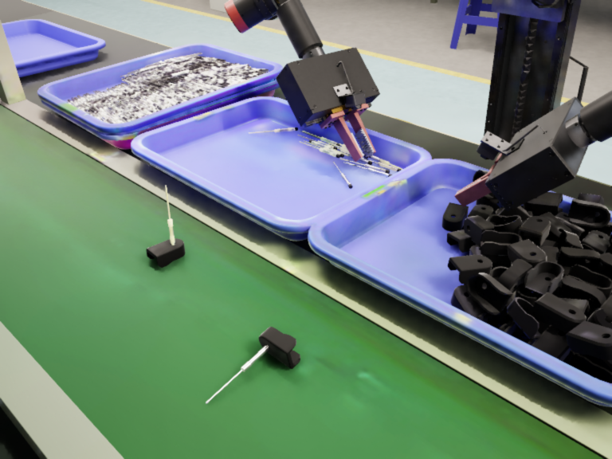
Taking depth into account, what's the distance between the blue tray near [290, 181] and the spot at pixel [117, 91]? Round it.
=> Best guess: 50 centimetres.
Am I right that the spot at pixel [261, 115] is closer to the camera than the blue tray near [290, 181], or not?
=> Nope
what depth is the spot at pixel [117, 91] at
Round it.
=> Depth: 120 centimetres.
